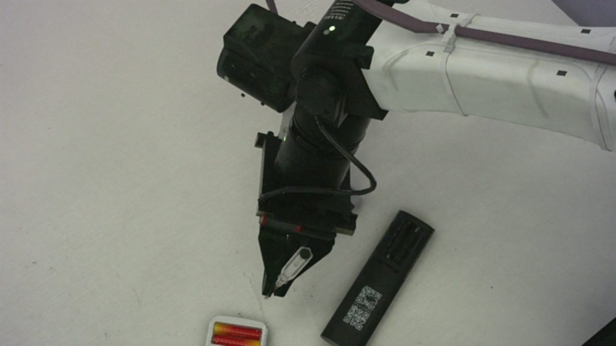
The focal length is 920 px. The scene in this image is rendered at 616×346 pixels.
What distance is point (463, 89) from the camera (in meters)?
0.554

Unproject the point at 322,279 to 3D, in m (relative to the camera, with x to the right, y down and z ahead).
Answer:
(0.014, 0.102, 0.881)

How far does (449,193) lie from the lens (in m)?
0.927

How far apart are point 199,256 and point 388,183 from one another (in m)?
0.203

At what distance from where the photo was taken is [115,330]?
0.851 m

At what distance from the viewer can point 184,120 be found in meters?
0.949

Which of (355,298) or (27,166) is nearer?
(355,298)

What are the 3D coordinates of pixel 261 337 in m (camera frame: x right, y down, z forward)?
(-0.043, 0.151, 0.842)

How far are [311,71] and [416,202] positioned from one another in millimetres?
347

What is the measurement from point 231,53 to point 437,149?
0.331 metres

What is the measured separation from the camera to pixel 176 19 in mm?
1003

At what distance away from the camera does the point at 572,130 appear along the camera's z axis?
20.68 inches

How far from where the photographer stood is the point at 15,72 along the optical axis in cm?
96.5

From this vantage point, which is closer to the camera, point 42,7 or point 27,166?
point 27,166

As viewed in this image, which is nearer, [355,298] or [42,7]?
[355,298]

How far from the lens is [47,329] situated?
848 mm

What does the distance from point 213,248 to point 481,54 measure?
1.398ft
